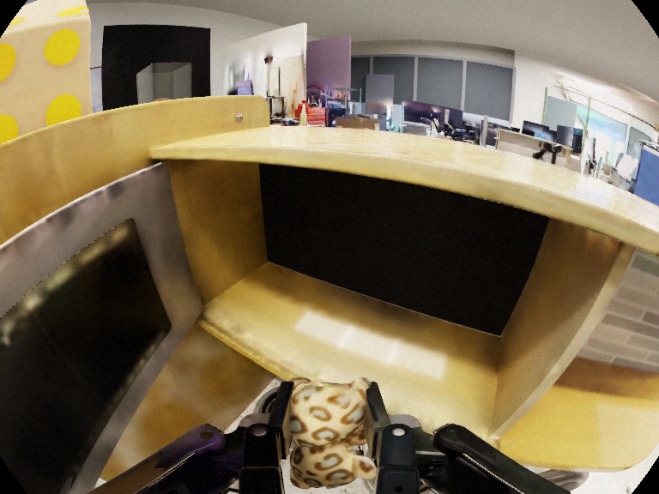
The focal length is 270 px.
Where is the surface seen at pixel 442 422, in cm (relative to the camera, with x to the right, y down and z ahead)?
(8.5, 13.2, 16.0)

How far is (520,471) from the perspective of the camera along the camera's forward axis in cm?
4.5

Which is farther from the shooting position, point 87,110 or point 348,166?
point 87,110

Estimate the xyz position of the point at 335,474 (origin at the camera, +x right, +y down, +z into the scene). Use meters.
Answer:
(0.003, 0.104, 0.092)

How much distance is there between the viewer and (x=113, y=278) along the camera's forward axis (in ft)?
0.46

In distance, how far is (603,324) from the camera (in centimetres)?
16.1

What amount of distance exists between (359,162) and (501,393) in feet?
0.67

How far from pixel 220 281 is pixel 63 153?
0.714 ft

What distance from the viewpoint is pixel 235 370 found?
350 millimetres

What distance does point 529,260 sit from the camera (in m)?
0.19

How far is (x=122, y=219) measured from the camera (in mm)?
146

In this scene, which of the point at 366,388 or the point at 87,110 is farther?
the point at 87,110

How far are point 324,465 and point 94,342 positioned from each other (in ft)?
0.51

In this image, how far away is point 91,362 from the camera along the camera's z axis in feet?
0.37

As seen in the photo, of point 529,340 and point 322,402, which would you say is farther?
point 529,340

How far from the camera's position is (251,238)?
0.32 meters

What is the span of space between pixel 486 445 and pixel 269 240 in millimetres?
320

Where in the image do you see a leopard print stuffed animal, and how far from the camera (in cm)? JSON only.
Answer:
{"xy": [313, 412], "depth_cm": 10.0}
